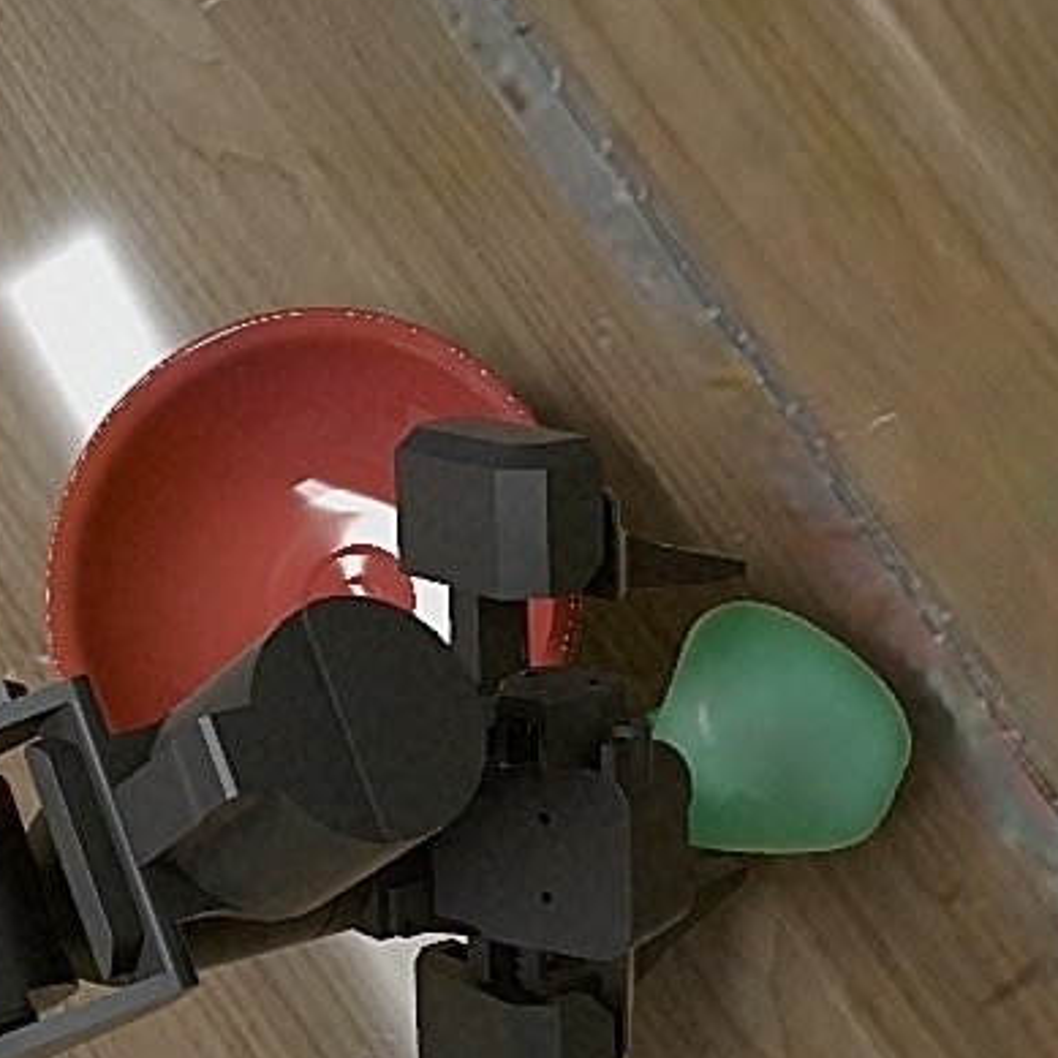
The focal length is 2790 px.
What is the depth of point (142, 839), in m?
0.618
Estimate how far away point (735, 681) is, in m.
0.760
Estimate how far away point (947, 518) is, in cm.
82.1
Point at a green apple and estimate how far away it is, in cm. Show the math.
Pixel: (762, 703)
Edges: (669, 690), (888, 807)
Apparent size = √((888 − 669)² + (807 − 690)²) = 248 px
Actual size ≈ 7.0 cm
Depth = focal length × actual size ÷ apparent size = 2790 × 7.0 ÷ 248 = 78.8 cm
